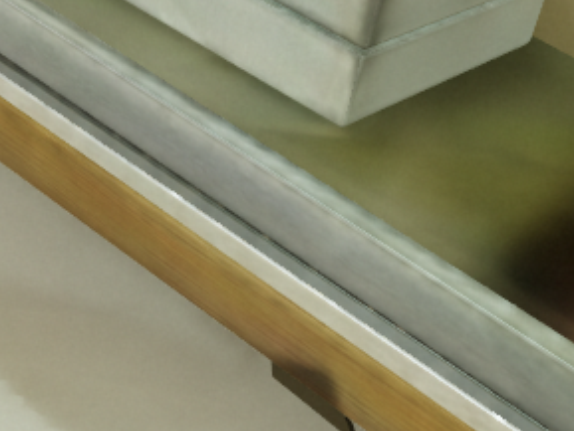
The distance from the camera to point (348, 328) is 35 centimetres.
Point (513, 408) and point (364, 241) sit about 6 centimetres from each other.
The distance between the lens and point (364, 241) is 35 centimetres.
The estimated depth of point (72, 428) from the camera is 45 centimetres.
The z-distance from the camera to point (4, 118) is 42 centimetres.
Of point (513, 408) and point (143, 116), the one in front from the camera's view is point (513, 408).
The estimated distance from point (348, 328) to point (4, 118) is 15 centimetres.
